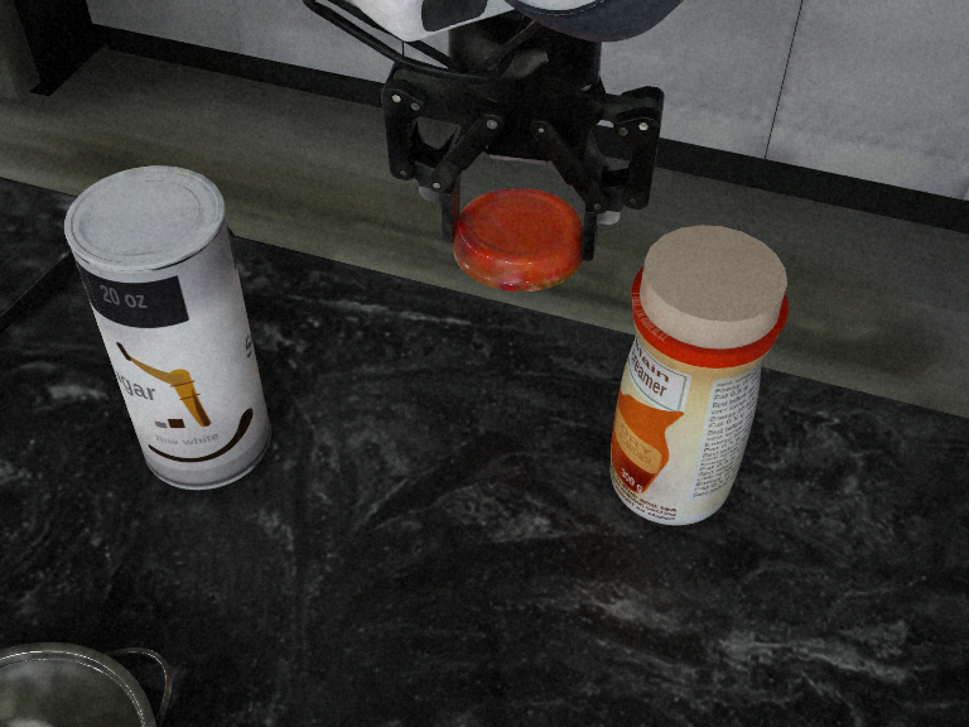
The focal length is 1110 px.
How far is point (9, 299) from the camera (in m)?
0.762
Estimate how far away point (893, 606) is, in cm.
60.8
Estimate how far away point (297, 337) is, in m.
0.740
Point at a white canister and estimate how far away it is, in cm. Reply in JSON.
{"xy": [199, 408], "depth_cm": 60.3}
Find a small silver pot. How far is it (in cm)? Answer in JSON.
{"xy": [162, 711], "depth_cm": 51.5}
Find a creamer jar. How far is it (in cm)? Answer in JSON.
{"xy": [669, 453], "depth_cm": 58.7}
